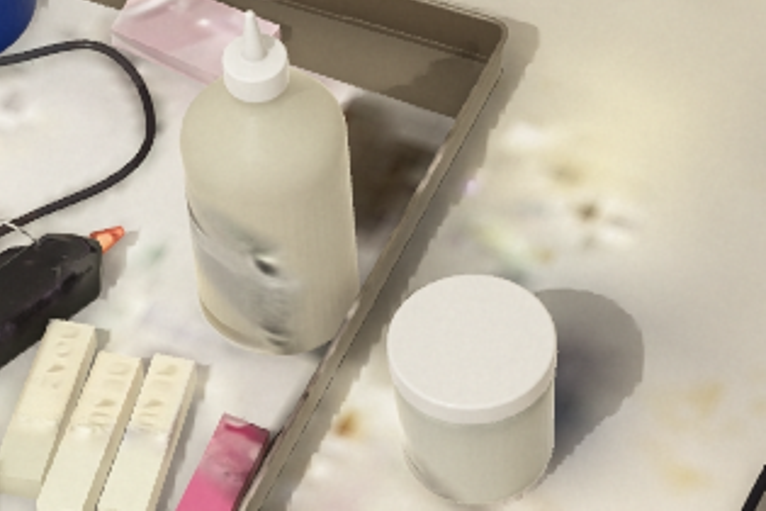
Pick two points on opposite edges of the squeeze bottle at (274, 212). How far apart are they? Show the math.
True size ≈ 7.7 cm
Endpoints: (190, 220), (352, 206)
Apparent size = √((352 - 190)² + (220 - 206)²) = 163 px
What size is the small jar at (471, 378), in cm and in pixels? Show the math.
True size ≈ 10.8 cm
Endpoints: (471, 275), (471, 503)
Apparent size = 503 - 275 = 228 px
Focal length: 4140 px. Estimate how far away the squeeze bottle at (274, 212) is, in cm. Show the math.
Depth = focal length × true size / apparent size = 4140 × 7.7 / 163 = 195.6 cm
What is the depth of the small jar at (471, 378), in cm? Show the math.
Depth = focal length × true size / apparent size = 4140 × 10.8 / 228 = 196.1 cm
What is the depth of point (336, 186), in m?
1.93
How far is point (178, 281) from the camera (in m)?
2.04
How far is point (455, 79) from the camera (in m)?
2.11
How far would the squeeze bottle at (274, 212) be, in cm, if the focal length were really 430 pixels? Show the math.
Depth = focal length × true size / apparent size = 430 × 7.7 / 163 = 20.3 cm
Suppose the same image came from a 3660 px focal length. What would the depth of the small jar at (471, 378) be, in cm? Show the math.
Depth = focal length × true size / apparent size = 3660 × 10.8 / 228 = 173.4 cm
